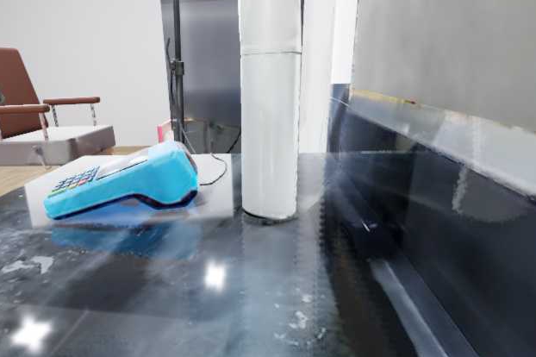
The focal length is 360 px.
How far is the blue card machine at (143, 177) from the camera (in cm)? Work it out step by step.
True size ≈ 15.7 cm
Edges: (53, 187), (198, 171)
Size in the image = √((198 − 53)² + (187 − 171)²) = 146 px
Distance from the camera = focal length × true size / size in the image = 360 × 15.7 / 146 = 38.7 cm
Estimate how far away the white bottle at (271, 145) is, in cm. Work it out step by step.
True size ≈ 14.7 cm
Edges: (271, 55), (271, 219)
Size in the image = 219 − 55 = 164 px
Distance from the camera = focal length × true size / size in the image = 360 × 14.7 / 164 = 32.3 cm
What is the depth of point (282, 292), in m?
0.242
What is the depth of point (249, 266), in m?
0.275
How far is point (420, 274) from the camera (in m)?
0.252
